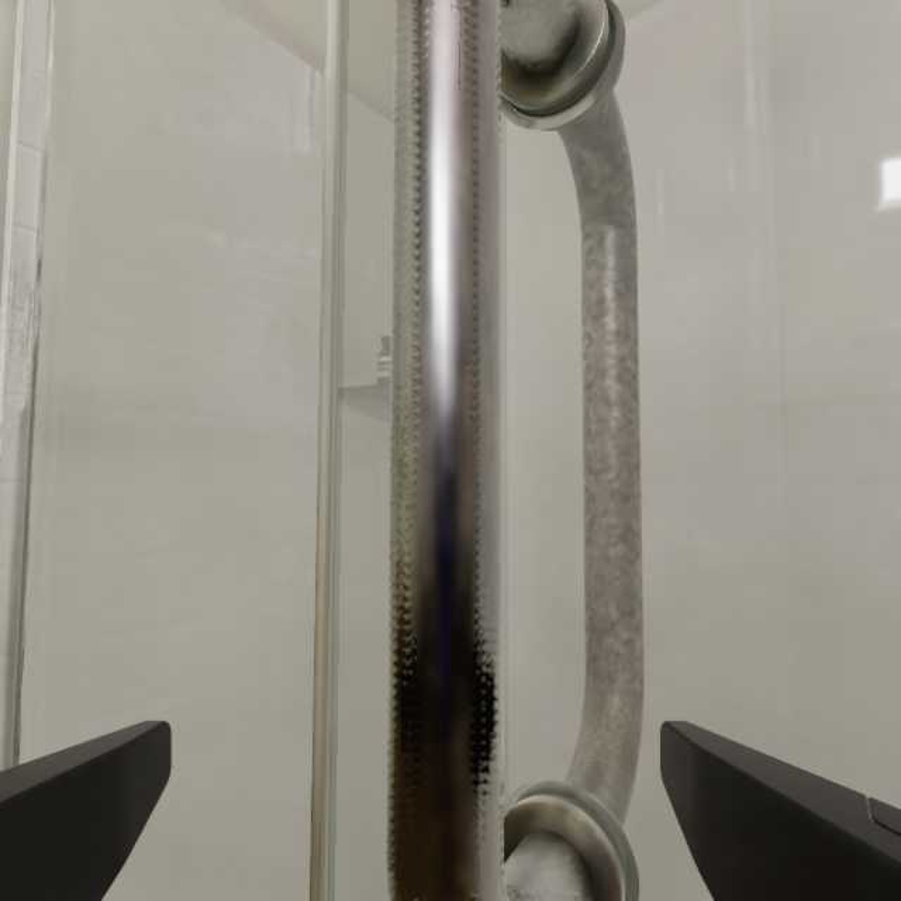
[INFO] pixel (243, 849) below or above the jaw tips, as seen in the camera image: below
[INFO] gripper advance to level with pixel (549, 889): 1.4cm
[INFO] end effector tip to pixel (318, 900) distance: 11.6cm
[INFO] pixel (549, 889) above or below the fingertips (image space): below
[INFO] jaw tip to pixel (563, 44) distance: 16.0cm
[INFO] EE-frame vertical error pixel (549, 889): 3.5cm down
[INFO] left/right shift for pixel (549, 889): 2.6cm to the right
